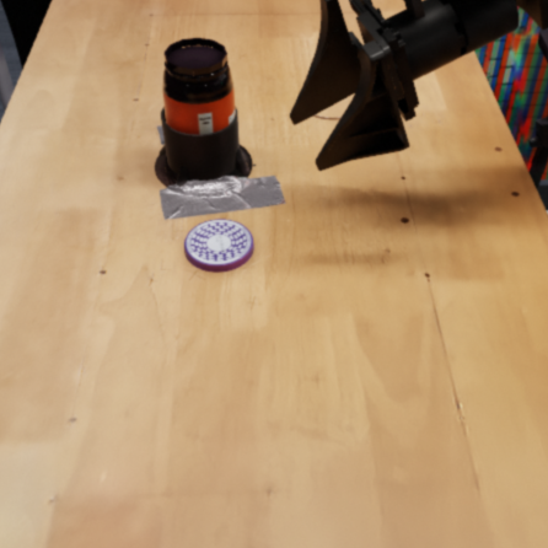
Where along the depth axis is the jar at 207,81, counting from the camera, in cm?

roughly 69.6 cm

distance from the spot at pixel 243,363 to the black cup holder at 210,184, in cm?

roughly 22.8 cm

From where this photo was taken, how far away is the spot at pixel 243,363, in cm?

roughly 61.4 cm

So which is further, the black cup holder at 210,184 or the spot at pixel 329,58?

the black cup holder at 210,184

